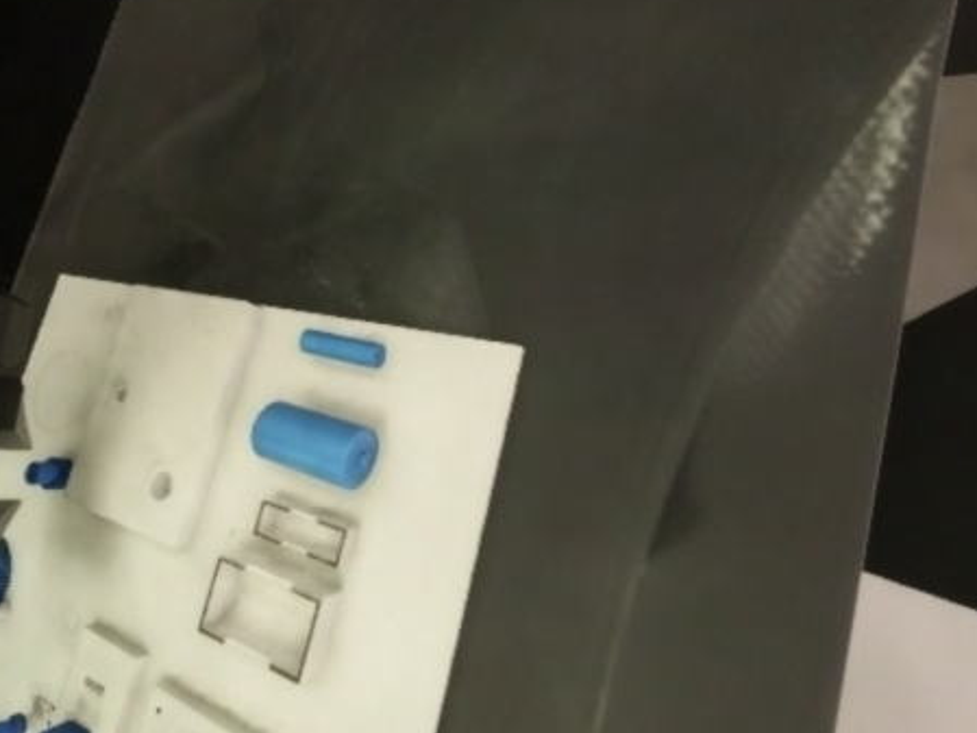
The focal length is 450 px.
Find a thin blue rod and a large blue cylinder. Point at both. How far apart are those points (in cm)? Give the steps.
Thin blue rod: pixel (373, 357), depth ≈ 23.7 cm
Large blue cylinder: pixel (292, 442), depth ≈ 22.1 cm
Gap across the image ≈ 5.7 cm
Depth gap = 23.7 - 22.1 = 1.6 cm
Distance = √(gap across the image² + depth gap²) = √(5.7² + 1.6²) = 5.9 cm
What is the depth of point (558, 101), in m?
0.252
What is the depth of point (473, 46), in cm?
27.9
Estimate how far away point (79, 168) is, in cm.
39.5
